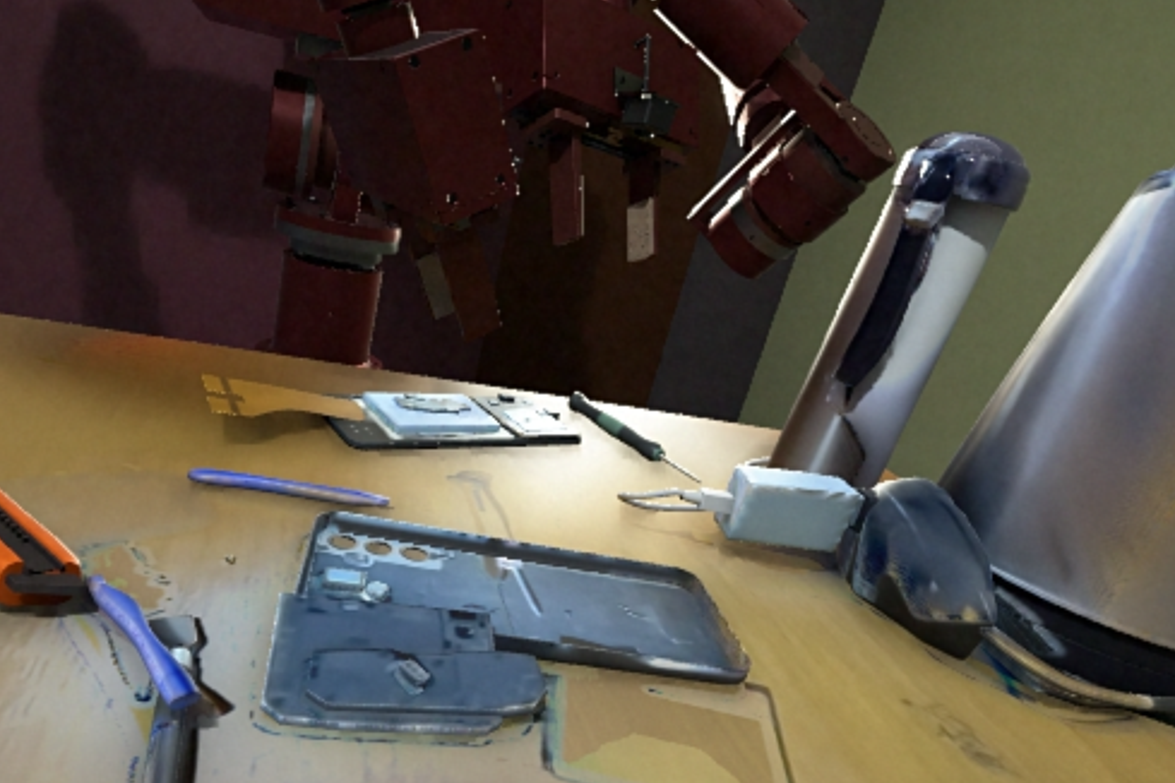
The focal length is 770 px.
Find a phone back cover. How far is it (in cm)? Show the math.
Position in the image: (500, 575)
Edges: (303, 562), (735, 634)
Size in pixels = √((735 - 303)² + (634 - 562)²) = 438 px
Real size ≈ 17.7 cm
Distance from the camera = focal length × real size / size in pixels = 770 × 17.7 / 438 = 31.1 cm
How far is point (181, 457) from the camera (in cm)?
36.6
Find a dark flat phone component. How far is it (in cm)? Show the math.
Position in the image: (376, 690)
Edges: (307, 680), (547, 685)
Size in pixels = √((547 - 307)² + (685 - 680)²) = 240 px
Real size ≈ 7.6 cm
Distance from the camera = focal length × real size / size in pixels = 770 × 7.6 / 240 = 24.4 cm
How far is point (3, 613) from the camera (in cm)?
24.1
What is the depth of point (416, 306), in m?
1.204
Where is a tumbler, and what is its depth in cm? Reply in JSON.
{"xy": [926, 279], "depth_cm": 43.4}
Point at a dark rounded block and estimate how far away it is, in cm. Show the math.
Position in the image: (902, 553)
Edges: (859, 514), (997, 610)
Size in pixels = √((997 - 859)² + (610 - 514)²) = 168 px
Real size ≈ 7.4 cm
Distance from the camera = focal length × real size / size in pixels = 770 × 7.4 / 168 = 33.9 cm
